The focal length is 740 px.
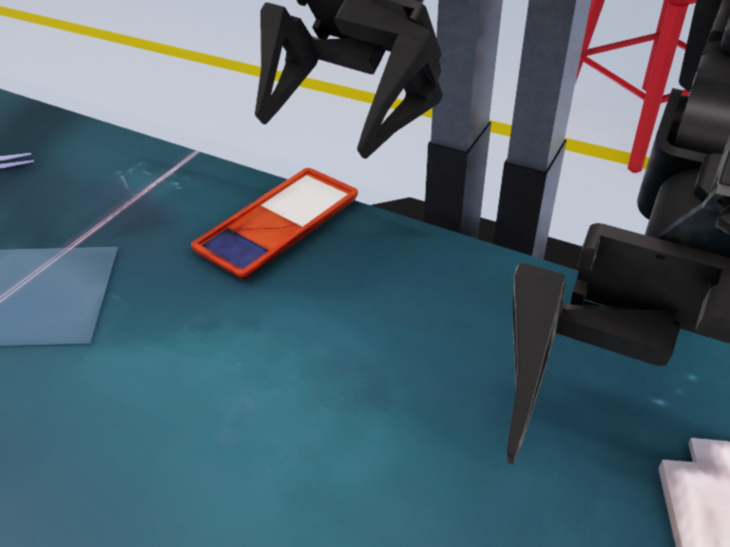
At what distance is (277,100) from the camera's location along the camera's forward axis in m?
0.545

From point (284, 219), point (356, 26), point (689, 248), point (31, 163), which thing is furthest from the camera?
point (31, 163)

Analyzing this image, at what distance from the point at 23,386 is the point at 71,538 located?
0.363 feet

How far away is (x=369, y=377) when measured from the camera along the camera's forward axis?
43.1cm

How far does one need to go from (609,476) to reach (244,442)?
191 millimetres

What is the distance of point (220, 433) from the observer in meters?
0.402

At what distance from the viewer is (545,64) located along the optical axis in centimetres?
75.4

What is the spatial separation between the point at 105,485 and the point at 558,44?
58.6 cm

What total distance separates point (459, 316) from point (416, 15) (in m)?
0.199

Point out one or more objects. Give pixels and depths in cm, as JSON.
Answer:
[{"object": "stool", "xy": [667, 16], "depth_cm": 169.1}]

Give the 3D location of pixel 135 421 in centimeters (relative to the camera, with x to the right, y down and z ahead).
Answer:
(-12.6, 8.1, 40.9)

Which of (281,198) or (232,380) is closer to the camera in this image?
(232,380)

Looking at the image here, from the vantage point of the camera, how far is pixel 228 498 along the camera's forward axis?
0.373 meters

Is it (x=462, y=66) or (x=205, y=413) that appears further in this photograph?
(x=462, y=66)

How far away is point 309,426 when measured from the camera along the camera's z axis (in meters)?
0.405

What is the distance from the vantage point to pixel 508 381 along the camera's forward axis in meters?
0.428

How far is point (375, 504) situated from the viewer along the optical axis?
1.211 ft

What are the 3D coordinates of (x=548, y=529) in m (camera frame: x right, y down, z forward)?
(0.089, 0.123, 0.358)
